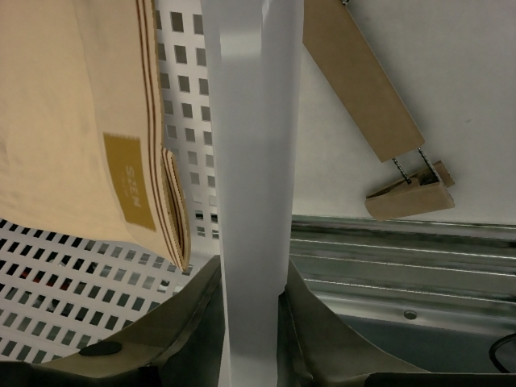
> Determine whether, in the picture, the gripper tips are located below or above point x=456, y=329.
Above
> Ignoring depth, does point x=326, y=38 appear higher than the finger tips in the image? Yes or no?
Yes
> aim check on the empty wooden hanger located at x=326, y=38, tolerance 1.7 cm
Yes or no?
No
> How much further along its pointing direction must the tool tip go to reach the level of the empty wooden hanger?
13.0 cm
